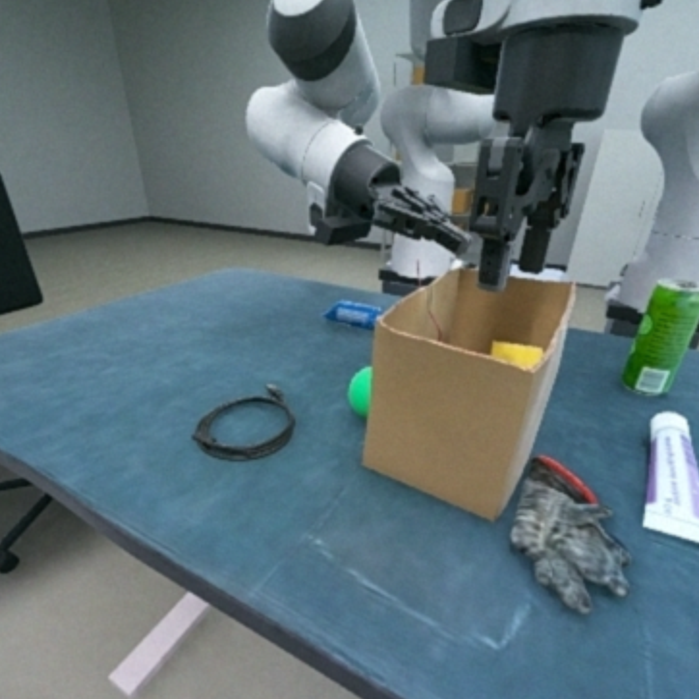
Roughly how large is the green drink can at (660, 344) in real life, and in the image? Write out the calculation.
True size ~ 14.9 cm
Endpoints: (641, 393), (686, 280)
Size in the image = sqrt((686 - 641)**2 + (393 - 280)**2) = 122 px
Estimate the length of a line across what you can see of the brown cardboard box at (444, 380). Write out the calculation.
True size ~ 15.8 cm
Endpoints: (372, 363), (546, 404)
Size in the image = sqrt((546 - 372)**2 + (404 - 363)**2) = 179 px
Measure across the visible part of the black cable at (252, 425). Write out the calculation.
True size ~ 10.6 cm
Endpoints: (200, 449), (290, 409)
Size in the image = sqrt((290 - 200)**2 + (449 - 409)**2) = 98 px
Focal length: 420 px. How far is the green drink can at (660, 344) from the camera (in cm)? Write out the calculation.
Distance from the camera = focal length * true size / size in the image = 420 * 14.9 / 122 = 51.3 cm
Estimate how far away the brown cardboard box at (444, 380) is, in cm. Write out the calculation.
Distance from the camera = focal length * true size / size in the image = 420 * 15.8 / 179 = 37.1 cm
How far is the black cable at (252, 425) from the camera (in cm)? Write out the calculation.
Distance from the camera = focal length * true size / size in the image = 420 * 10.6 / 98 = 45.4 cm
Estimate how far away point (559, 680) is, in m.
0.252
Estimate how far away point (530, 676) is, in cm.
25.4
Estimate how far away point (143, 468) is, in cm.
41.3
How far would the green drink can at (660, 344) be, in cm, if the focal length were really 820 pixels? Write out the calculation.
Distance from the camera = focal length * true size / size in the image = 820 * 14.9 / 122 = 100.1 cm
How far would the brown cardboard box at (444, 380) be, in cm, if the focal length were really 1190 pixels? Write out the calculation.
Distance from the camera = focal length * true size / size in the image = 1190 * 15.8 / 179 = 105.0 cm
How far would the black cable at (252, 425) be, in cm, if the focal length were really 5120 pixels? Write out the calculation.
Distance from the camera = focal length * true size / size in the image = 5120 * 10.6 / 98 = 553.8 cm
